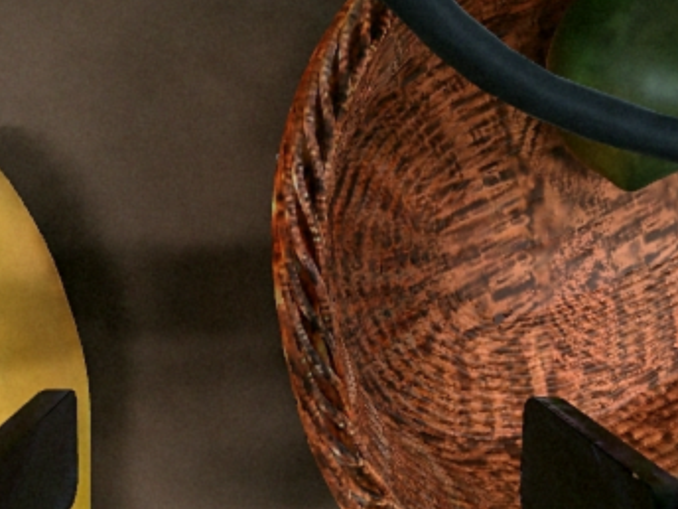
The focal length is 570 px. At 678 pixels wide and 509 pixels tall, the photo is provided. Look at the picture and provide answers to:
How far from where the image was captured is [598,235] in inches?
10.21

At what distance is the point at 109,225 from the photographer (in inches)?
7.46

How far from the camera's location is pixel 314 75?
146 millimetres

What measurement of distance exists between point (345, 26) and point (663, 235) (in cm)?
19.8

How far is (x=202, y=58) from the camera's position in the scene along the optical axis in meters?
0.200

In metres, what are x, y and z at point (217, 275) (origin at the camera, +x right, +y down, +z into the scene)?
(-0.045, 0.008, 0.207)

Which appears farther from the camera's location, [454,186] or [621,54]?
[454,186]

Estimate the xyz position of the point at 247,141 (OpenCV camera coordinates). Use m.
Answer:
(-0.035, -0.042, 0.210)

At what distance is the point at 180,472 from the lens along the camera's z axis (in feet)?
0.674

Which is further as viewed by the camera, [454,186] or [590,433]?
[454,186]

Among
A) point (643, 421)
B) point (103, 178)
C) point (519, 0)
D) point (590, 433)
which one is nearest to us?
point (590, 433)

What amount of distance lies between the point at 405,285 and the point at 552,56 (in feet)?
0.327

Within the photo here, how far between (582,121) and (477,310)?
17.4 centimetres

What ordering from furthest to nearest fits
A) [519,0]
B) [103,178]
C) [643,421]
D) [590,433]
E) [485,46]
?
[643,421]
[519,0]
[103,178]
[590,433]
[485,46]

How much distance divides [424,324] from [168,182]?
0.110 metres

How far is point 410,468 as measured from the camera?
0.200m

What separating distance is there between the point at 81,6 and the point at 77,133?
1.66 inches

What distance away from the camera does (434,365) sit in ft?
0.749

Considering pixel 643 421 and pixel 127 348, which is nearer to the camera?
pixel 127 348

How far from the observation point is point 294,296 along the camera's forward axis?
5.71 inches

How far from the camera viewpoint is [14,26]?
17.3 cm

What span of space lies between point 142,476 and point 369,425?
8.3cm

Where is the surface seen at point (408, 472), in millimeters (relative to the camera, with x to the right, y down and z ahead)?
(22, 72, 197)
